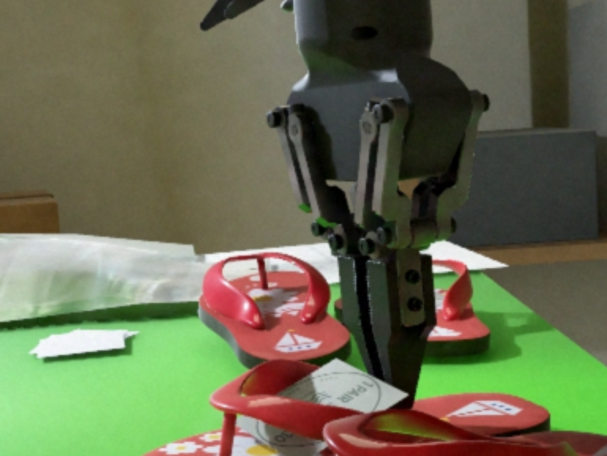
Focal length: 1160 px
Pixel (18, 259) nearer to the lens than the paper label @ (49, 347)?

no

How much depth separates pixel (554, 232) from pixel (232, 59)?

1 ft

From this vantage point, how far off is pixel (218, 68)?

7 ft

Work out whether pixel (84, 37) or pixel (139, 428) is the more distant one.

pixel (84, 37)

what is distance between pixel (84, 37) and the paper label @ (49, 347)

5 ft

